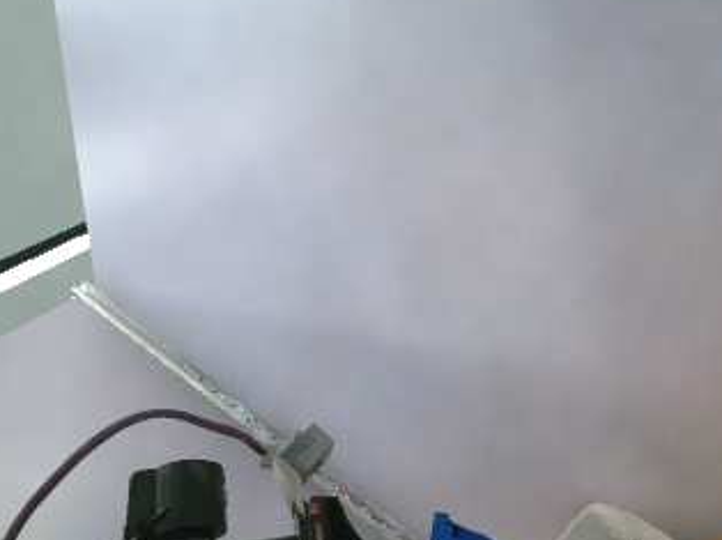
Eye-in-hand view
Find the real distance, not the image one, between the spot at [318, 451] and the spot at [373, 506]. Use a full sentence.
The straight-line distance between the spot at [318, 451] and the spot at [373, 506] is 18.3 inches.
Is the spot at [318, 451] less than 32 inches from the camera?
yes
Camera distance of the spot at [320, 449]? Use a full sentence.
The distance from the camera to the spot at [320, 449] is 16.2 inches.
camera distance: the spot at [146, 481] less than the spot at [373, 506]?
yes
